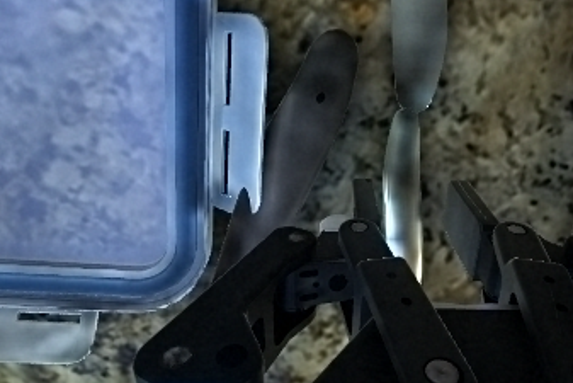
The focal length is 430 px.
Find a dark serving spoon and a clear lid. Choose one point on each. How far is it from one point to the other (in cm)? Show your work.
Dark serving spoon: pixel (332, 57), depth ≈ 16.0 cm
Clear lid: pixel (29, 101), depth ≈ 16.6 cm
Gap across the image ≈ 11.8 cm
Depth gap = 16.6 - 16.0 = 0.6 cm
Straight-line distance = √(gap across the image² + depth gap²) = √(11.8² + 0.6²) = 11.8 cm
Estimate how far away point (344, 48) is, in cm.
16.1
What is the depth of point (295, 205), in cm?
16.9
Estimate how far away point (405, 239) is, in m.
0.187
